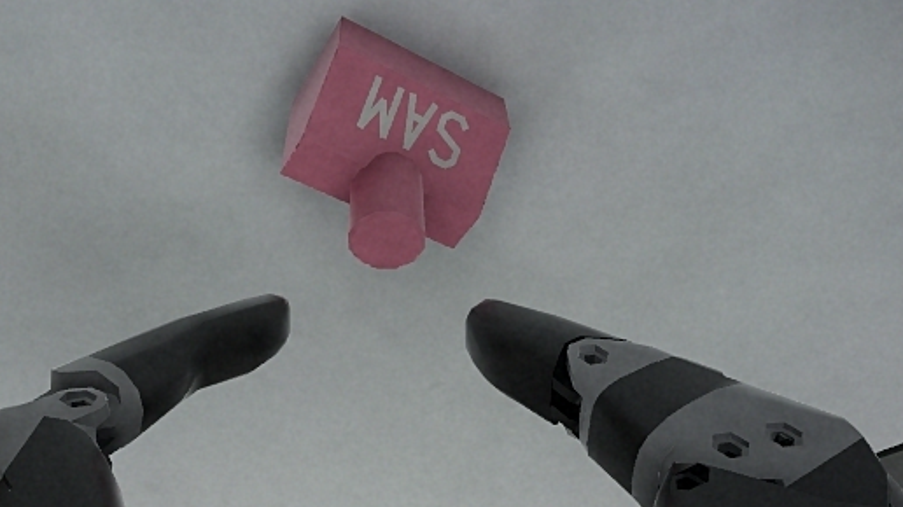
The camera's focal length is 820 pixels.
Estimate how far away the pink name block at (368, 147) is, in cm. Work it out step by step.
Actual size ~ 4.5 cm
Opposite edges: (290, 107), (482, 206)
Size in the image = sqrt((482 - 290)**2 + (206 - 107)**2) = 216 px
Distance from the camera = focal length * actual size / size in the image = 820 * 4.5 / 216 = 17.1 cm
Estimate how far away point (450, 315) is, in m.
0.223
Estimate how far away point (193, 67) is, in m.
0.174
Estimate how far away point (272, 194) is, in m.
0.196
